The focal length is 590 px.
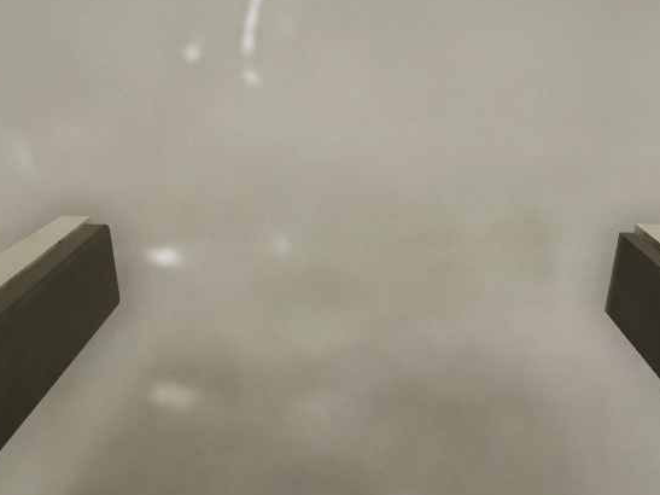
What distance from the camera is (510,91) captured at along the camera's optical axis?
0.350ft

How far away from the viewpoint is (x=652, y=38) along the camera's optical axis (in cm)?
10.6

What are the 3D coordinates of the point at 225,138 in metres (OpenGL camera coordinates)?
(-0.019, 0.020, -0.108)

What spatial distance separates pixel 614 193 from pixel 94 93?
0.316 feet

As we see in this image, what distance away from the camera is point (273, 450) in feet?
0.335

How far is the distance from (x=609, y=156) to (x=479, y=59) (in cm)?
2.9

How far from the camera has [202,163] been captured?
108mm

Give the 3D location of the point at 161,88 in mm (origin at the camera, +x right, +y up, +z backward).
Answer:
(-31, 29, -110)

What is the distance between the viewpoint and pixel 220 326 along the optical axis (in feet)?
0.344

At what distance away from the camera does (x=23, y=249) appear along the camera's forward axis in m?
0.072

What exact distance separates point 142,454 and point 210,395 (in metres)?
0.015

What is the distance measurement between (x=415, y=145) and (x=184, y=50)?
0.046 m

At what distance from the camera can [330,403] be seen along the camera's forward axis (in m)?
0.103

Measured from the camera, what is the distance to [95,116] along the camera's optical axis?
11.0 centimetres

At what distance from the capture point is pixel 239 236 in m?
0.106

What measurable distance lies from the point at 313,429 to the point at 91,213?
0.055 meters

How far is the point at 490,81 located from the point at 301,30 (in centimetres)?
3.6

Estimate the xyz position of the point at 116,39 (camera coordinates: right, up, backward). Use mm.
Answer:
(-40, 39, -111)
